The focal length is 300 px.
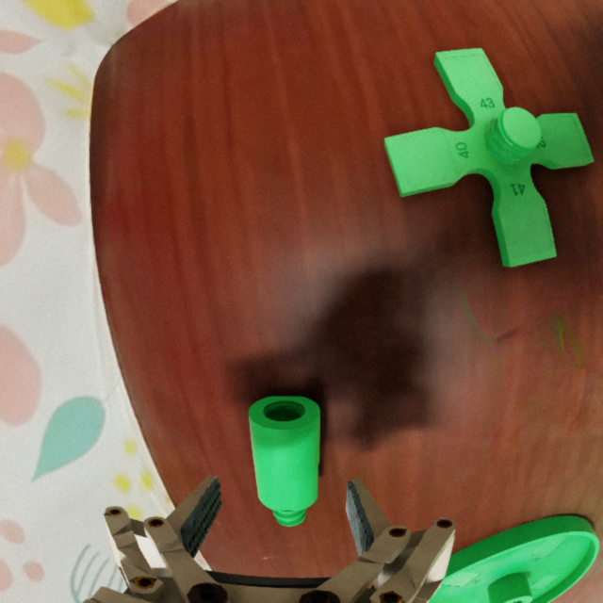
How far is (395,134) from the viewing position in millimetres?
148

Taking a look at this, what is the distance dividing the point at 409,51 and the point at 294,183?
11.8 cm

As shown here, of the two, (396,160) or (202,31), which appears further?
(202,31)

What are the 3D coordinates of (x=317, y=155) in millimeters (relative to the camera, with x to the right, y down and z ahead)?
(9, -85, 162)

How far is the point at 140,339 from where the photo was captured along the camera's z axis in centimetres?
21.7

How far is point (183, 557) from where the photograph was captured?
0.210 ft

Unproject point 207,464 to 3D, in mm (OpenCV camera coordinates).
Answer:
(-79, 137, 220)

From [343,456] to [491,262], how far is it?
0.507ft

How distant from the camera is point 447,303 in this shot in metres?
0.16

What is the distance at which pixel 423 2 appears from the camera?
0.403ft

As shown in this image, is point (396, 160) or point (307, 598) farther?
point (396, 160)

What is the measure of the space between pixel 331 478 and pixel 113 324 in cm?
21.4

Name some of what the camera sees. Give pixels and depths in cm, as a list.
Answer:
- green column [286,480]: 15.4 cm

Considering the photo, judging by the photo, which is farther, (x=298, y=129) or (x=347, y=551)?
(x=347, y=551)

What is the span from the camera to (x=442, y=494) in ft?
0.56

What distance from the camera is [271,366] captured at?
0.621 ft

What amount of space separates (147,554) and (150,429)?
0.18 metres

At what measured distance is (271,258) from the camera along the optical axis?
178 mm
